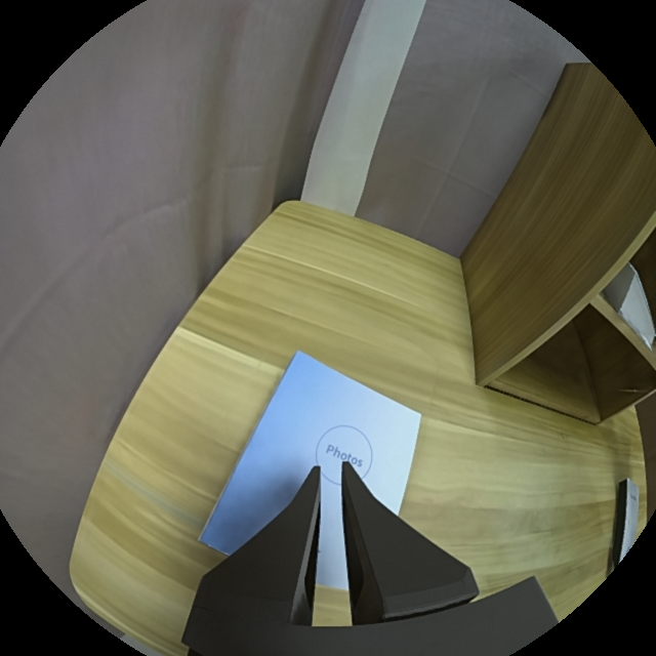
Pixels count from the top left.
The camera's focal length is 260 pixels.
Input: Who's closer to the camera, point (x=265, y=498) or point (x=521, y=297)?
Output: point (x=265, y=498)
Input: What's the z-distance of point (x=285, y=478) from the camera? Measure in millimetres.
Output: 143
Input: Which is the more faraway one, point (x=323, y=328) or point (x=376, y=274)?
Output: point (x=376, y=274)
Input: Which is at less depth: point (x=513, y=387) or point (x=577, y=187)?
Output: point (x=577, y=187)
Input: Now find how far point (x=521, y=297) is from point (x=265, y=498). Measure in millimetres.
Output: 294
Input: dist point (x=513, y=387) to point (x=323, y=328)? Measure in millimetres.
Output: 237
